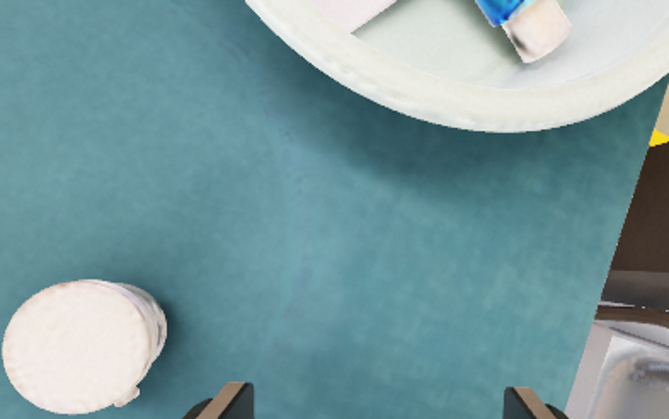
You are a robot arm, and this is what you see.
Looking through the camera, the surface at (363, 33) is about 10.7 in away.
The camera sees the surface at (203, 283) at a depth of 10.0 in.
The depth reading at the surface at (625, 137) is 11.3 in.
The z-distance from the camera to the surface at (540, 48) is 10.0 in.
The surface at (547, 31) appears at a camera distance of 9.8 in.
